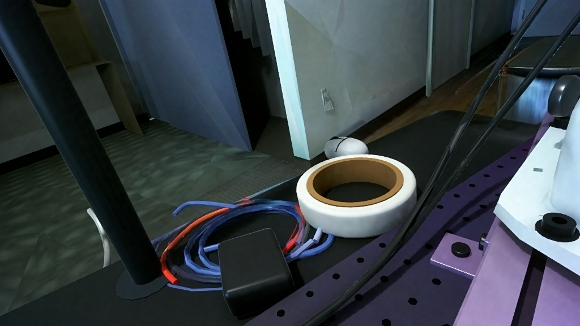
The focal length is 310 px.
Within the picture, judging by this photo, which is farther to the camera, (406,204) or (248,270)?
(406,204)

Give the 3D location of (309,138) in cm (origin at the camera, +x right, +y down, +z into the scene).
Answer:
(11.3, -13.9, 179.8)

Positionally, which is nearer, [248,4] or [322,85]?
[322,85]

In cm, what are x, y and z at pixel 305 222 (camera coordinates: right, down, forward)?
(1.6, 6.2, 32.4)

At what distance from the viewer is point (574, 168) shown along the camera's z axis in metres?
0.151

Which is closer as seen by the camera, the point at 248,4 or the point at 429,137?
the point at 429,137

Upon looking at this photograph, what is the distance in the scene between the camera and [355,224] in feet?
0.930

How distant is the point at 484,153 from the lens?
15.33 inches

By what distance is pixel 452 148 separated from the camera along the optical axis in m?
0.244

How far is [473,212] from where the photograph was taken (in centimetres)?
28.0

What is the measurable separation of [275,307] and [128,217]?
0.143 meters

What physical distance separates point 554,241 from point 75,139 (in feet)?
0.964

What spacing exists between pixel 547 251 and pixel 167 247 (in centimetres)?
31.0

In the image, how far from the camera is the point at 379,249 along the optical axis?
0.260 metres

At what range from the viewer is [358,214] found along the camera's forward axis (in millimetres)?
279

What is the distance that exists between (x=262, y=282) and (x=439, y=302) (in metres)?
0.122

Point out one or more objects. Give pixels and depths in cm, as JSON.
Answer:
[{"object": "power brick", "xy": [247, 274], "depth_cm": 23.6}]

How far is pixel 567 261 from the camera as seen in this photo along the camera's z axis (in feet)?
0.469
